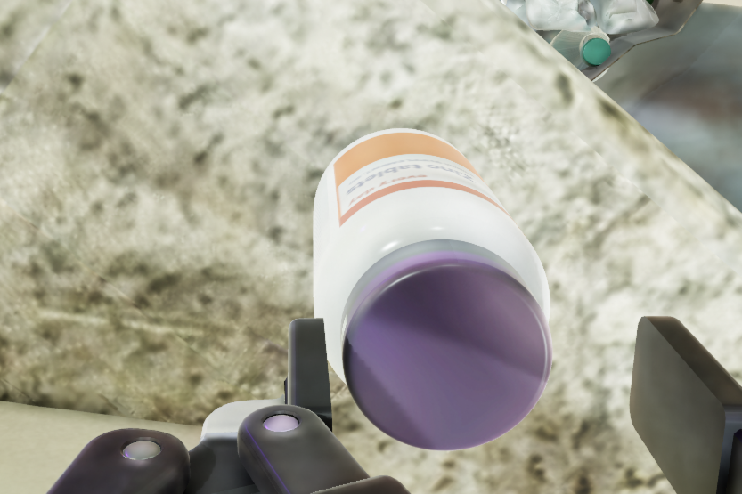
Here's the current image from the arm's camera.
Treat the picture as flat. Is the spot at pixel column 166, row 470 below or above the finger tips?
In the picture, the spot at pixel column 166, row 470 is below the finger tips.

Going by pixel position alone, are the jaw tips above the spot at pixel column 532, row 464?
Yes.

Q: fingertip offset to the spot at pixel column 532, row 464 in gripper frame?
0.042 m right, 0.087 m down and 0.102 m forward, relative to the hand.

